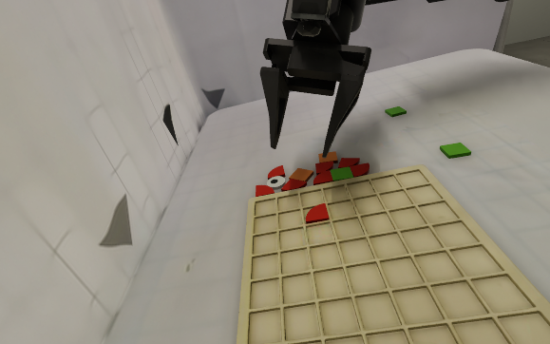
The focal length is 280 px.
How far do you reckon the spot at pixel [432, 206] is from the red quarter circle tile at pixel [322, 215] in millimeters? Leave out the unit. 108
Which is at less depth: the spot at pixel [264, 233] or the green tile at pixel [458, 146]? spot at pixel [264, 233]
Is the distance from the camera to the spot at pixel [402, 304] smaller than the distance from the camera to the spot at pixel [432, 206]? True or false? True
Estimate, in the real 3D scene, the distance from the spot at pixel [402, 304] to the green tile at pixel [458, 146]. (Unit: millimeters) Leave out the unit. 234
